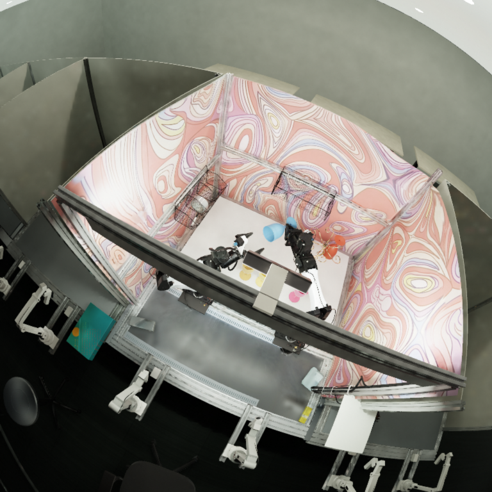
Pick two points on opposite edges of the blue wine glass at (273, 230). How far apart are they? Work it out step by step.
Actual size ~ 11.2 cm
Opposite edges: (264, 236), (284, 225)
Size in pixels = sqrt((284 - 264)**2 + (236 - 225)**2) = 23 px
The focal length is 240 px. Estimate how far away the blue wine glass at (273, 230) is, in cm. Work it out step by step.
Depth = focal length * actual size / size in pixels = 240 * 11.2 / 23 = 116.9 cm
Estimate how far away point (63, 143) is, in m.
1.472
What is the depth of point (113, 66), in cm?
120.4
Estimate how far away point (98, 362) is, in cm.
168.8
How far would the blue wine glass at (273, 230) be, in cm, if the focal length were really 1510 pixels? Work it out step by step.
Depth = focal length * actual size / size in pixels = 1510 * 11.2 / 23 = 735.3 cm
